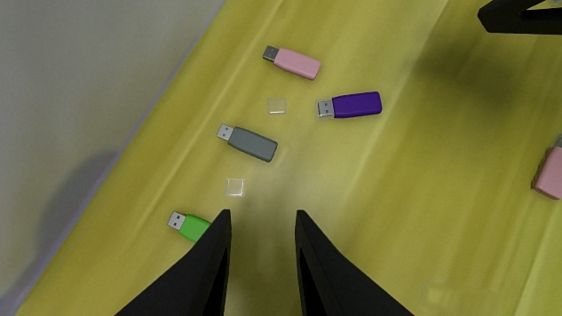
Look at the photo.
Fingertips to the pink usb drive at x=558, y=173: how far? (in centimetres) Round it.
Answer: approx. 25 cm
Operator check: the purple usb drive at x=359, y=101 left or right of TCP?
Answer: right
I want to know the distance between the gripper fingertips and the grey usb drive at x=250, y=141. (in centimetres) Round it.
Answer: approx. 12 cm
how far ahead along the gripper direction is the purple usb drive at x=359, y=101
(in centimetres) Round it.
Answer: approx. 14 cm
Left/right offset of point x=283, y=67 with respect to the end effector? (in centimetres) Round it.
Answer: 2 cm right
